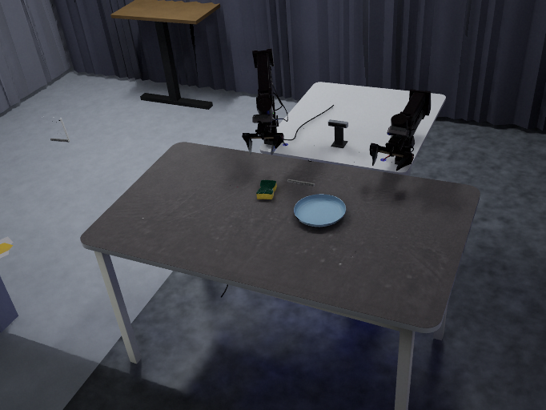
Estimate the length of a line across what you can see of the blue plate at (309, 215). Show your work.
True size ≈ 19.6 cm
Edges: (294, 210), (345, 210)
Size in the image = 345 − 294 = 51 px
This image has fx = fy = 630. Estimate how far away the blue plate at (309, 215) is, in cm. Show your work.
Distance = focal length × true size ÷ size in the image = 630 × 19.6 ÷ 51 = 242.1 cm
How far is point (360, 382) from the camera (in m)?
2.687
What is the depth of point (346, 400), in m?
2.621
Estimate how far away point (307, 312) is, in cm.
304.7
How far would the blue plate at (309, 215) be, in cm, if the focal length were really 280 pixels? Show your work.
Distance = focal length × true size ÷ size in the image = 280 × 19.6 ÷ 51 = 107.6 cm
